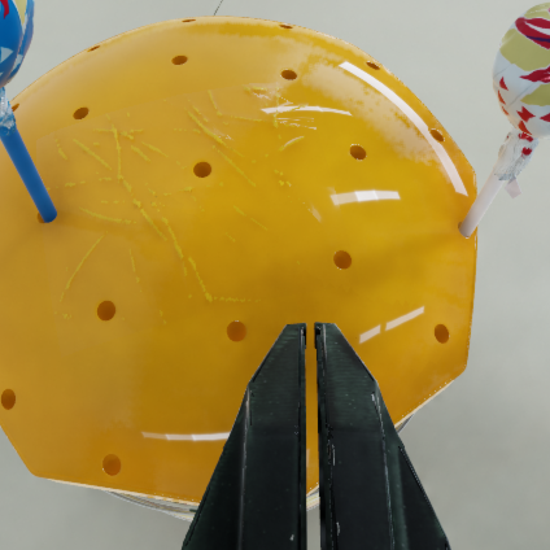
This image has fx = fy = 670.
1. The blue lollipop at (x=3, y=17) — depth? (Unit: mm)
95
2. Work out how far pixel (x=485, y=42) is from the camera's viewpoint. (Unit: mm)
450
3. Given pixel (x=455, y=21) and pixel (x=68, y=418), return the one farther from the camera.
pixel (x=455, y=21)
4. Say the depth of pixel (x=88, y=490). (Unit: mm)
346
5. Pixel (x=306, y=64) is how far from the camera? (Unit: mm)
181
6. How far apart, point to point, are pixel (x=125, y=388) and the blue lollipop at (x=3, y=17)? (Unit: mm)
83
